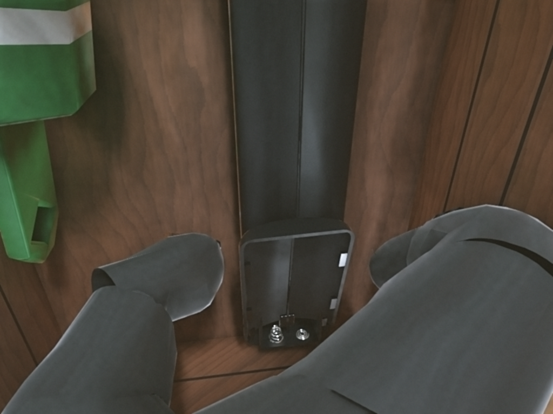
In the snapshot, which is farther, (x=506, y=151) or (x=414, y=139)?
(x=414, y=139)

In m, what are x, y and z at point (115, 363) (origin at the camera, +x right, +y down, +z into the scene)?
(-0.028, 0.027, 0.061)

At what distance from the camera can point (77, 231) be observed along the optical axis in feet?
0.40

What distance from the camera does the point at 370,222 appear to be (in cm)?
13.7

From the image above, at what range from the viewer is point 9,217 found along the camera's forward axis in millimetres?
90

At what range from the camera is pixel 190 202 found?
0.12 meters

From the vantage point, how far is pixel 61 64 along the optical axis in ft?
0.24

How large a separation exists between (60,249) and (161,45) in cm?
7.8

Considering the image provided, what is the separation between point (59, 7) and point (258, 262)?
0.08m

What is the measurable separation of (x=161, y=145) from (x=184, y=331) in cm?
8.2

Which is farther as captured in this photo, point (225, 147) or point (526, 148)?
point (225, 147)

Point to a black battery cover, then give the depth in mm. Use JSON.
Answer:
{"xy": [285, 257], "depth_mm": 118}

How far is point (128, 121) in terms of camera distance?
0.349 feet

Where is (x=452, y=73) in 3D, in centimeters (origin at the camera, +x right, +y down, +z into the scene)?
(5.4, -4.1, 10.7)

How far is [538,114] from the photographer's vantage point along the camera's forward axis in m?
0.08

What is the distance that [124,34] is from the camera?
0.314 ft

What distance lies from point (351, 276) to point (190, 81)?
0.10 meters

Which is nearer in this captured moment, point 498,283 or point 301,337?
point 498,283
